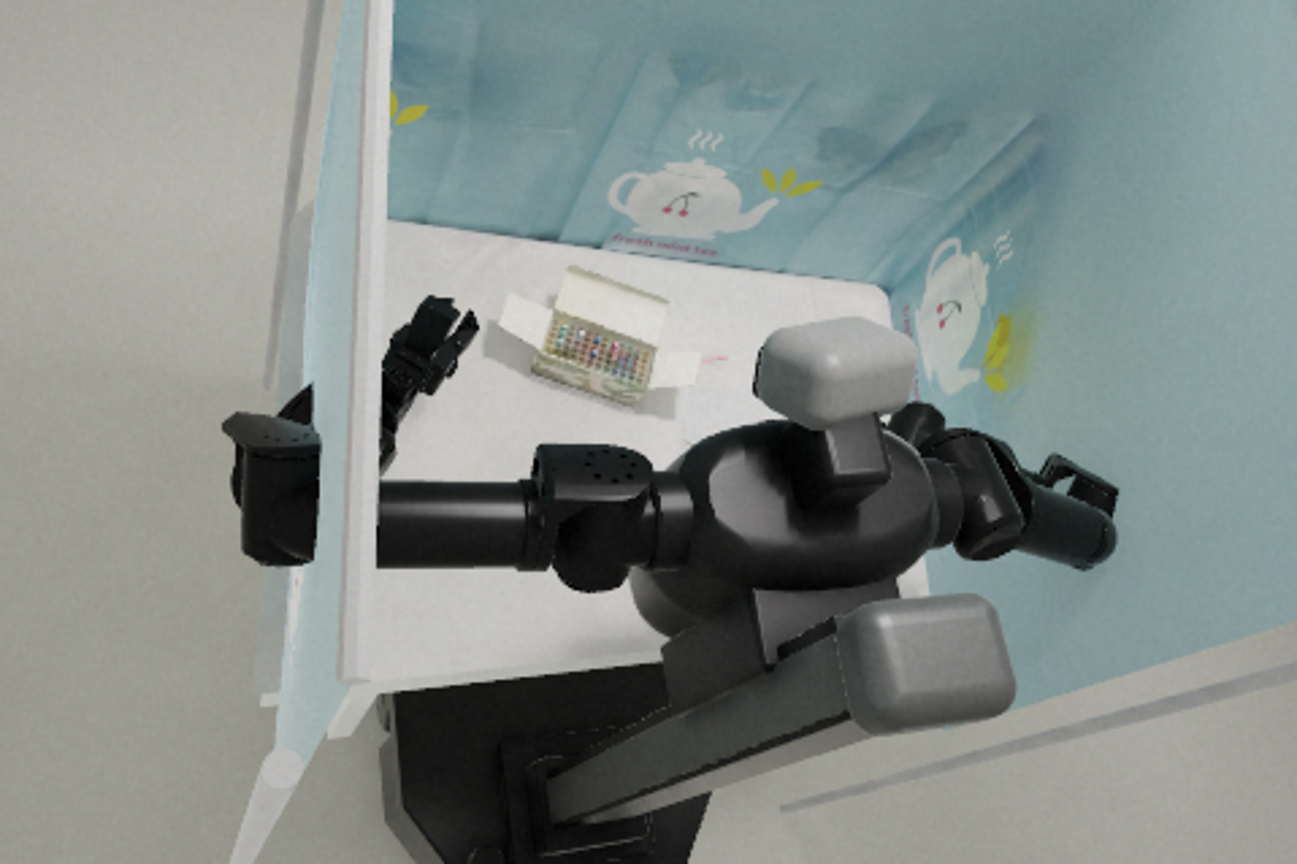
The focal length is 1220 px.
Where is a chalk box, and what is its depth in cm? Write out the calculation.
Pixel: (534, 326)
Edge pixels: (506, 303), (698, 369)
Size in the image = √((698 - 506)² + (369 - 303)²) = 203 px
Physical size ≈ 30.7 cm
Distance = focal length × physical size / size in the image = 1220 × 30.7 / 203 = 184.5 cm
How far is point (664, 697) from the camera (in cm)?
223.6
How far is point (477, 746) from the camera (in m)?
2.081
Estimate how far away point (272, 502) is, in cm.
113.1
